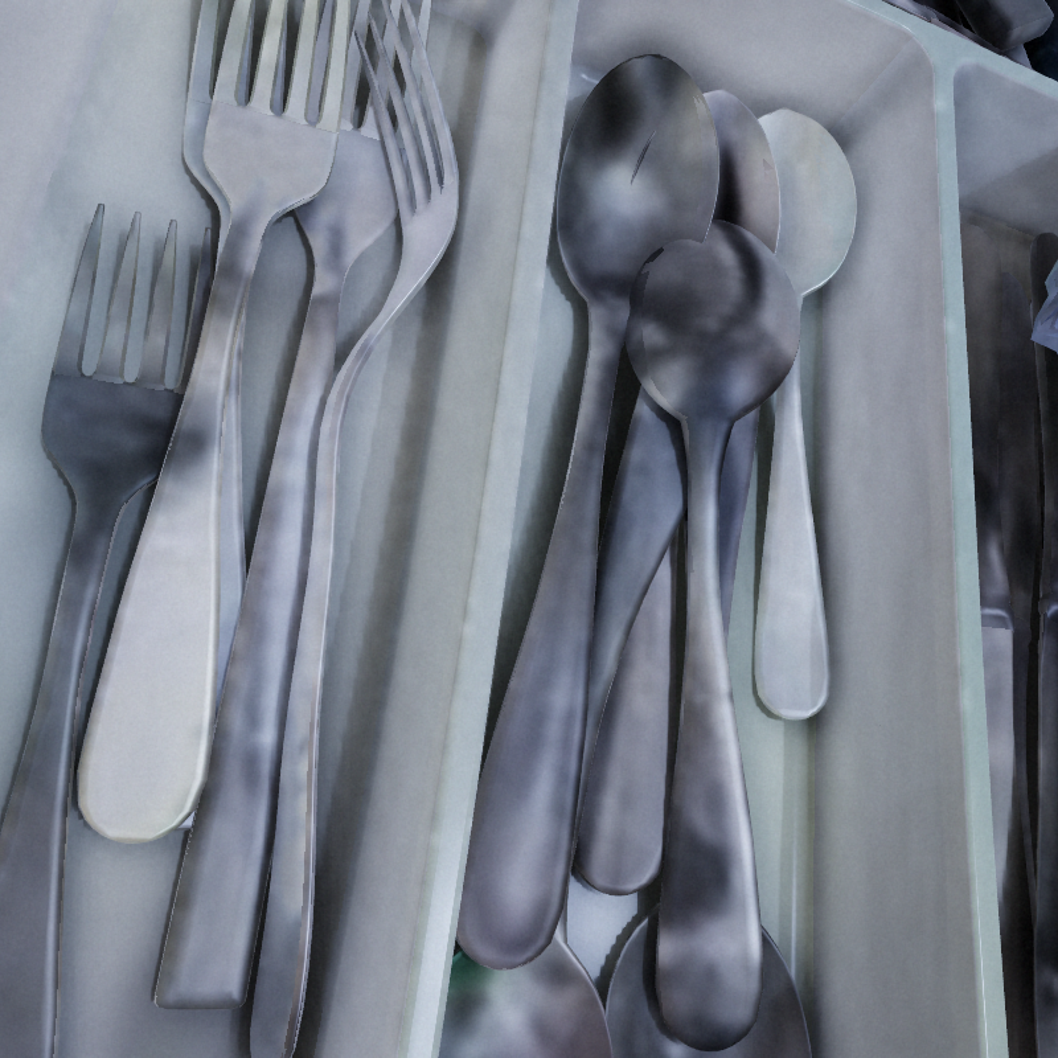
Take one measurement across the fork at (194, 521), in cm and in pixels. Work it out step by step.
Physical size ≈ 14.2 cm
Edges: (129, 843), (276, 116)
Apparent size = √((276 - 129)² + (843 - 116)²) = 742 px
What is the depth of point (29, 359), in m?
0.169
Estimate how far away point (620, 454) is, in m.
0.208
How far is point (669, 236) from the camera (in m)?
0.219
